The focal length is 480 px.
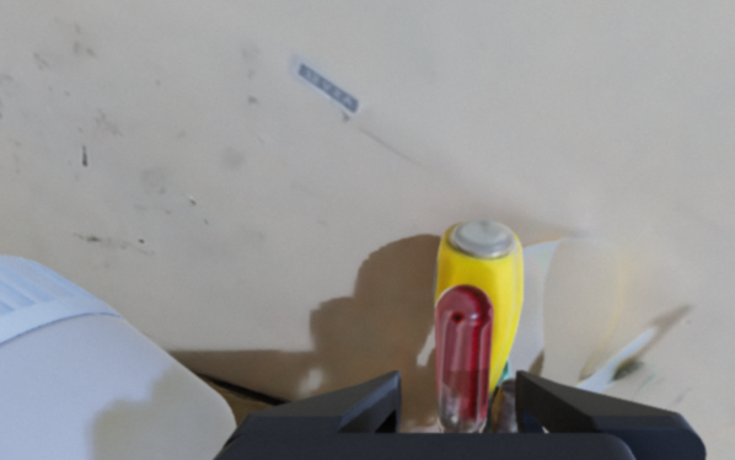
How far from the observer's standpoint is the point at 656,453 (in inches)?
2.98

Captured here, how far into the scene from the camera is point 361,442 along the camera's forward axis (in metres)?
0.082

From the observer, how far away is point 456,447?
78 millimetres

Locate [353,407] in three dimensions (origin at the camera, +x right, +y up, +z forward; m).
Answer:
(0.000, -0.037, 0.098)

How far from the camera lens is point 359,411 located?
4.02 inches

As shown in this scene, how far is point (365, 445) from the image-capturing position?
0.081 m

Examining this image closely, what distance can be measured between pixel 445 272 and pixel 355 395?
0.244ft

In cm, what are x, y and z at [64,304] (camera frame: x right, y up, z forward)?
(-12.1, -3.4, 23.1)

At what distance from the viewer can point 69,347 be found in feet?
0.696

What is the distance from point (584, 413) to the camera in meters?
0.083

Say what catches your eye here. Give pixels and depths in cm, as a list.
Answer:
- red handled screwdriver (475, 308): 14.8 cm

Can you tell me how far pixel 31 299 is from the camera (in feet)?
0.734
